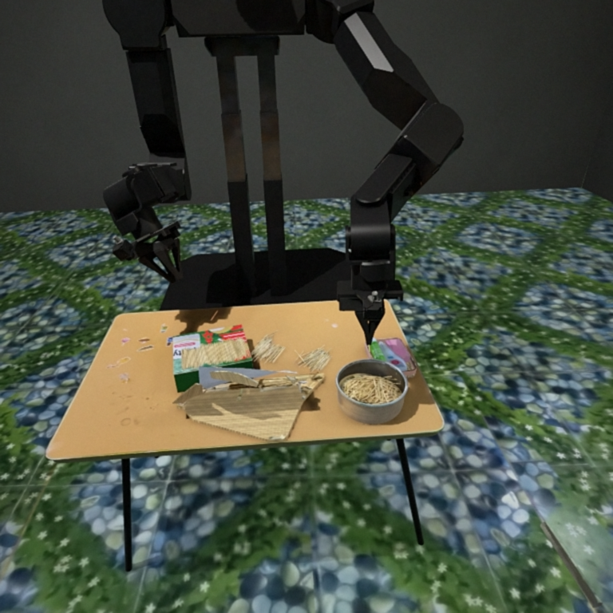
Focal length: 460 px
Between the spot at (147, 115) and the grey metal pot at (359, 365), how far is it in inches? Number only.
28.3

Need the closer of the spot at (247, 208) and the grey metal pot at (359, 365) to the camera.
grey metal pot at (359, 365)

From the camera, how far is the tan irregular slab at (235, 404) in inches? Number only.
30.0

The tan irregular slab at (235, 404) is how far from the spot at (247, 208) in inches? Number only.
25.0

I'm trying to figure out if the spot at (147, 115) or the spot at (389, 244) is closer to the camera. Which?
spot at (389, 244)

